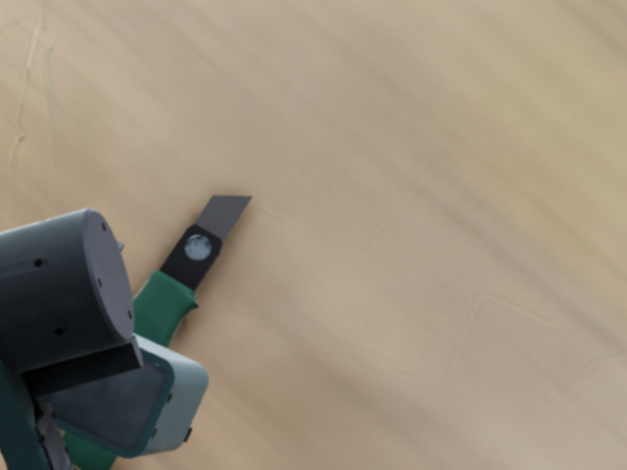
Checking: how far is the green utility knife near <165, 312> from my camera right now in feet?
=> 4.9
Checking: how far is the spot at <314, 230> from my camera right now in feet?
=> 5.0
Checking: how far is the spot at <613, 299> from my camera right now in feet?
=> 4.9
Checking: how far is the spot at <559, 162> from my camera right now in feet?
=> 5.0
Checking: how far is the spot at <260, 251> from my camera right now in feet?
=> 5.0
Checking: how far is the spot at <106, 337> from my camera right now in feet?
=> 3.6
